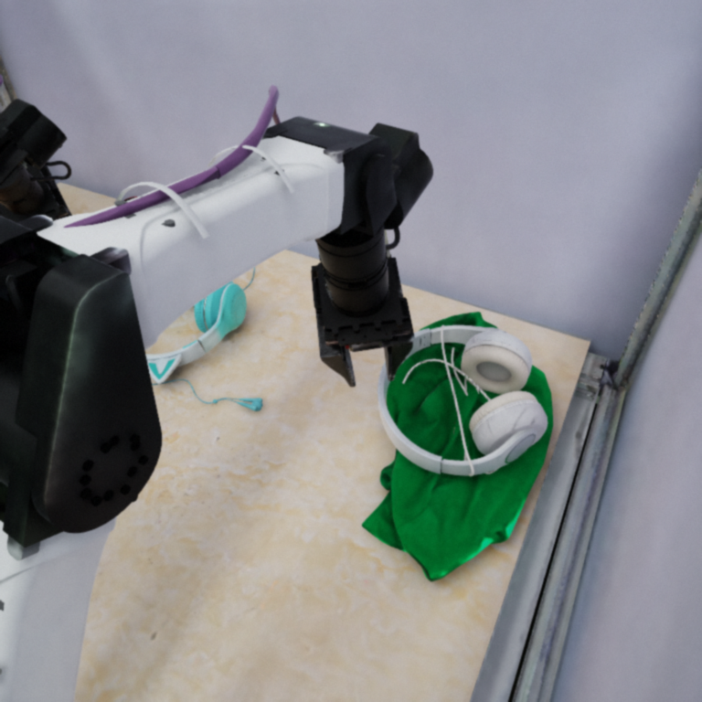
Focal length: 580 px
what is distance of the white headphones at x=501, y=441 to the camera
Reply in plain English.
It's 61.6 centimeters away.
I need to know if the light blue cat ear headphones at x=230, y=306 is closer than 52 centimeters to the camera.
no
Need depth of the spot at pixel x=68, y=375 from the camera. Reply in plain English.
It's about 22.5 centimeters away.
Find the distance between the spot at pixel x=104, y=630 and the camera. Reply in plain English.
About 55.7 centimeters.
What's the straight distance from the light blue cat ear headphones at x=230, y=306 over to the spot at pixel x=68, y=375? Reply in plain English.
Approximately 60.7 centimeters.
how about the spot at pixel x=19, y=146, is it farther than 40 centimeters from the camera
yes
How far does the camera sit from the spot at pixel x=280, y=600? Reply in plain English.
The camera is 57.7 centimeters from the spot at pixel x=280, y=600.
